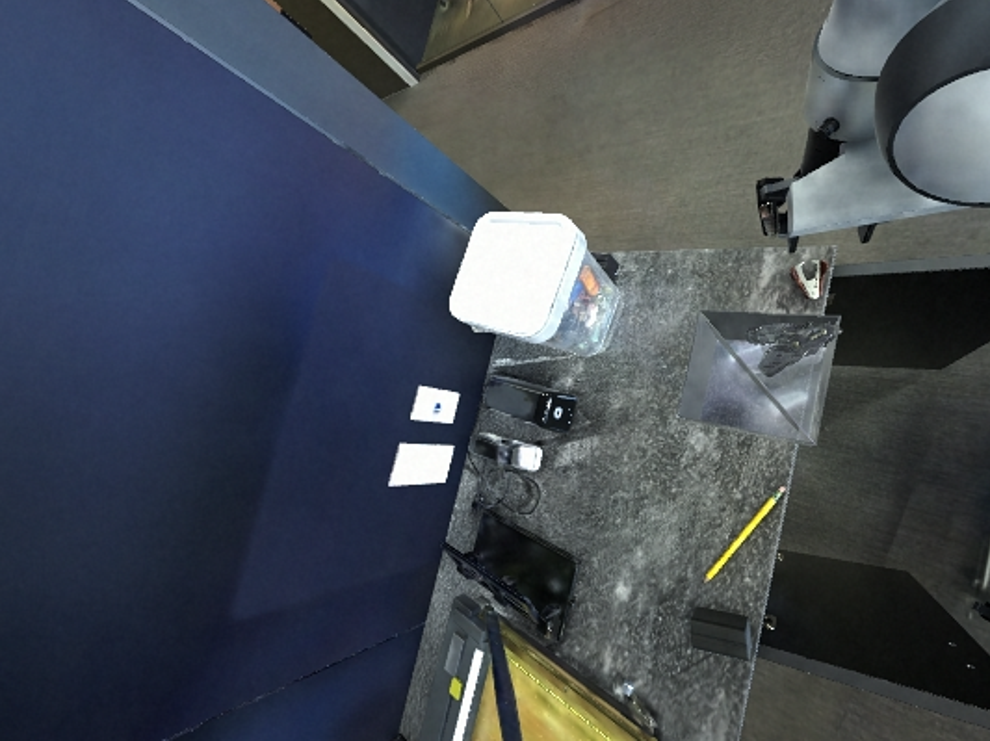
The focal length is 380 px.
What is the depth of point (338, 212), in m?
0.59
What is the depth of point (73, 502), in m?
0.42
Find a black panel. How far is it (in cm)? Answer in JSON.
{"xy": [929, 662], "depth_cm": 53.9}
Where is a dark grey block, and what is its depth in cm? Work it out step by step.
Position in the image: (729, 630)
Edges: (717, 655), (726, 611)
Apparent size = sqrt((726 - 717)**2 + (655 - 611)**2) = 45 px
Actual size ~ 6.0 cm
Distance = focal length * actual size / apparent size = 380 * 6.0 / 45 = 50.7 cm
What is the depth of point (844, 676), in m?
0.51
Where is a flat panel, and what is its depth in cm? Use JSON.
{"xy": [886, 307], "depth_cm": 67.5}
